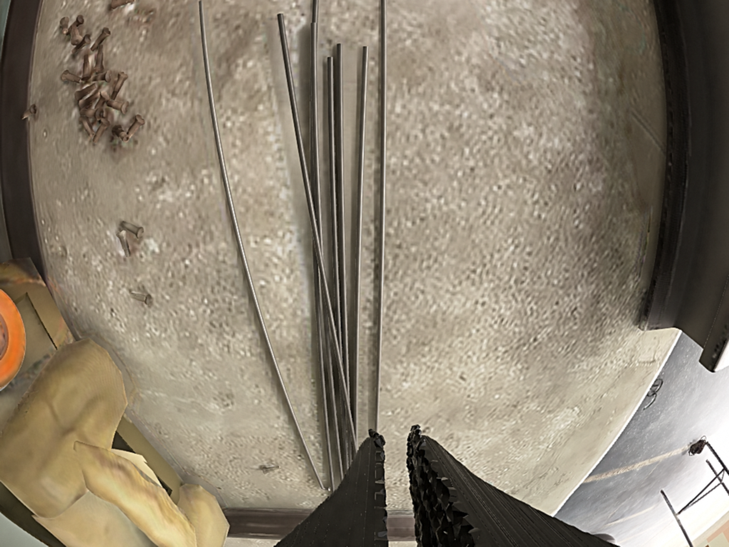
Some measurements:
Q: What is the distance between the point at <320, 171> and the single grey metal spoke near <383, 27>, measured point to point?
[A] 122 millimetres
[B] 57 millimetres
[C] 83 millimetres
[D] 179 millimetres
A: [B]
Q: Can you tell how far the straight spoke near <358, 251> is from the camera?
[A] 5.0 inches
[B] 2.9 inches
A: [A]
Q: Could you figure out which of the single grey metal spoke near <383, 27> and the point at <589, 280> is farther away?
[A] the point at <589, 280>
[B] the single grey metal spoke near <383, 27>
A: [A]
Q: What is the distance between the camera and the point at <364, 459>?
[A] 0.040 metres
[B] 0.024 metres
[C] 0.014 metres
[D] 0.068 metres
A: [D]
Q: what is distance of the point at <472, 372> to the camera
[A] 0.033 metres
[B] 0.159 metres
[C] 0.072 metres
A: [B]
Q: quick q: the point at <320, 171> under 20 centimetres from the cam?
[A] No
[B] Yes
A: [B]
